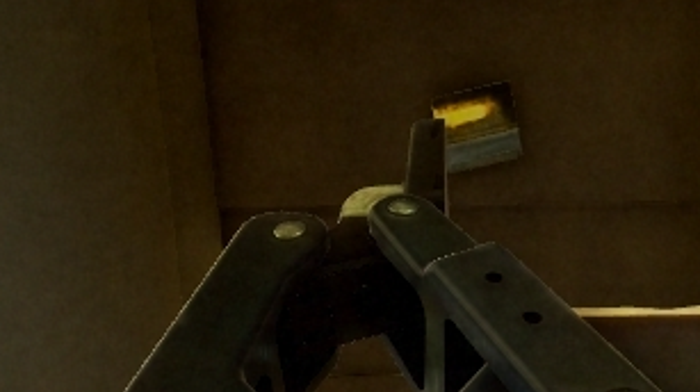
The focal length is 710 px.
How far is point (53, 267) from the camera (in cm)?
23.6
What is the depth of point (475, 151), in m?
0.39
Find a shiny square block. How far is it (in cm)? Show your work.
Location: (479, 135)
Edge pixels: (469, 89), (487, 165)
Apparent span = √((487 − 469)² + (165 − 89)²) = 78 px
Real span ≈ 4.4 cm
Distance = focal length × real span / apparent span = 710 × 4.4 / 78 = 40.1 cm
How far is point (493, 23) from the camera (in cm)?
38.7
